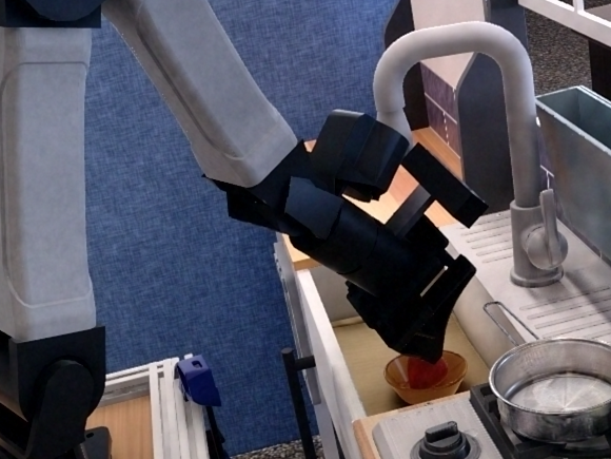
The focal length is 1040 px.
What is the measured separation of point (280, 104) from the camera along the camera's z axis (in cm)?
148.1

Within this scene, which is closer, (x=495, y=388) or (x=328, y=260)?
(x=495, y=388)

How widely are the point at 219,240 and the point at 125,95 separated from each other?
0.829 feet

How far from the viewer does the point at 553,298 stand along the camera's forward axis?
36.42 inches

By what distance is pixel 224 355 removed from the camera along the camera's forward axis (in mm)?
1609

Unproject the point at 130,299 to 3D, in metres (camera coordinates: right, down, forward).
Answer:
(-0.260, 0.103, 1.552)

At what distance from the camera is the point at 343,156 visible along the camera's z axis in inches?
32.44

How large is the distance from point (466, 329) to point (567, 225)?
15.5 cm

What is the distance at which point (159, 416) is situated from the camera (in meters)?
0.833

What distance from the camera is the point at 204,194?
151.2 cm

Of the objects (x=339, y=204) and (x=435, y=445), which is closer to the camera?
(x=435, y=445)

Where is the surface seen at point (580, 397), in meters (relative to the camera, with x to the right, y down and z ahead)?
(0.193, 0.117, 0.722)

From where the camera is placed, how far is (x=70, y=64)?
64.7cm

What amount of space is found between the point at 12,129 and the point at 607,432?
16.68 inches

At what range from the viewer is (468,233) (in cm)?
108.4

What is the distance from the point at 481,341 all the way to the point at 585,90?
0.898 ft

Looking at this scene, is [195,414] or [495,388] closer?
[495,388]
